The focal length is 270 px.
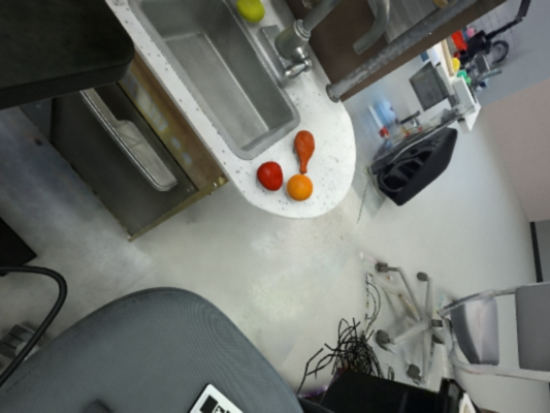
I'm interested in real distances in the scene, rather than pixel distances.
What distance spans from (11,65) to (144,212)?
523mm

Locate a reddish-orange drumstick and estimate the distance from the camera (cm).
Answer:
(301, 139), 44.1 cm

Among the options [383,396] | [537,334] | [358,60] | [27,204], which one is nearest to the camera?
[358,60]

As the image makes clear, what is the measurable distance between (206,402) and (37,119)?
72.3cm

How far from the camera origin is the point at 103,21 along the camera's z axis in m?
0.159

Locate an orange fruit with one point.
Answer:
[301, 183]

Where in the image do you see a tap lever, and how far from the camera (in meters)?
(292,71), 0.442 meters

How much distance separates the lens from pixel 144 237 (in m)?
0.812

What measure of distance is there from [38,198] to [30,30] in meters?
0.721

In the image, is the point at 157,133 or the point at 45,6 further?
the point at 157,133

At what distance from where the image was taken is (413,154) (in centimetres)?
152.6

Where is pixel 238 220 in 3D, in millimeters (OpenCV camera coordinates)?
(-136, 54, 1032)

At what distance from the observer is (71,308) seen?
26.48 inches

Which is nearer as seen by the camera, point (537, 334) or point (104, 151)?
point (104, 151)

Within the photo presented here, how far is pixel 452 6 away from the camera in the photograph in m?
0.400

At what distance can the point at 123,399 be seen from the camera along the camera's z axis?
0.320 m

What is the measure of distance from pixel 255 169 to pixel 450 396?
3.153 feet

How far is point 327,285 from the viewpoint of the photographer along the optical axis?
125.3 centimetres

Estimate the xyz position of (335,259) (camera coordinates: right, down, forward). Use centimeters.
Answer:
(31.3, 26.9, 133.6)

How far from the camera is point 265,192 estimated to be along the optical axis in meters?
0.397

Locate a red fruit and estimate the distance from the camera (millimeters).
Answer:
[270,182], 374 millimeters
